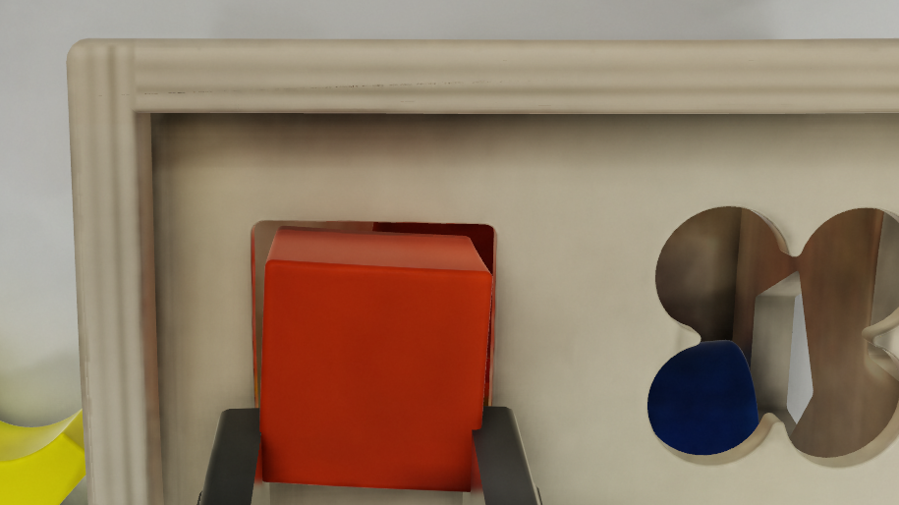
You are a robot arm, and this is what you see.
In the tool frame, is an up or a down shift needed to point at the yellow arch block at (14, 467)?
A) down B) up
A
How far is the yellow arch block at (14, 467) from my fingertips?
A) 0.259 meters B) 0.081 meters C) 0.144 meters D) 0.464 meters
C
